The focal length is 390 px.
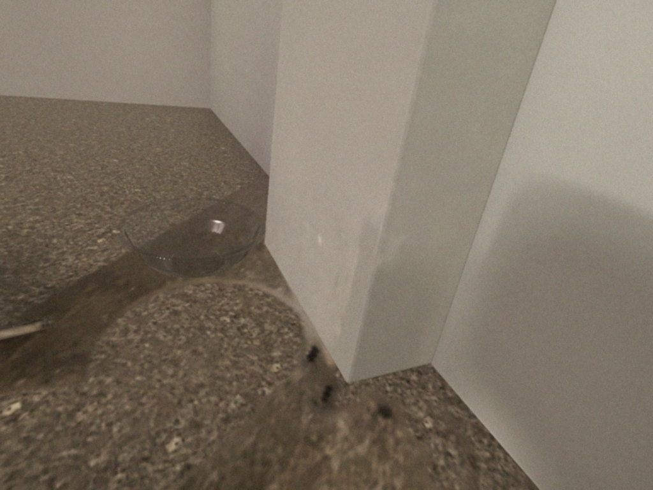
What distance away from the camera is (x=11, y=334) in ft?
1.108

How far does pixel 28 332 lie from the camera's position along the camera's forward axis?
0.346 m

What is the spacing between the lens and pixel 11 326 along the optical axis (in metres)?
0.339

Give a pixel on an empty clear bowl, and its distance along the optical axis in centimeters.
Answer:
[176, 225], 53.0 centimeters

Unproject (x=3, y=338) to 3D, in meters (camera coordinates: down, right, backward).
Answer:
(0.080, -0.276, -0.336)

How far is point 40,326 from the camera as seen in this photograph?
0.351m

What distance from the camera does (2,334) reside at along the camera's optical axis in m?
0.334

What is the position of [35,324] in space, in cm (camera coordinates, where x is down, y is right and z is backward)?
(7.1, -25.9, -34.9)

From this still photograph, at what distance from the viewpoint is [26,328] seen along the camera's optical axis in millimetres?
344

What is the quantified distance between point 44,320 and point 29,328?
0.012 meters

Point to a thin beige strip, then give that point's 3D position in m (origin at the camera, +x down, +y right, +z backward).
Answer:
(34, 327), at (0.073, -0.259, -0.348)

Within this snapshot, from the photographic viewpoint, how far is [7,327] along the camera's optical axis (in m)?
0.338

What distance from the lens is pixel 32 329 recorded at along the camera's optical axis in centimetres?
34.7
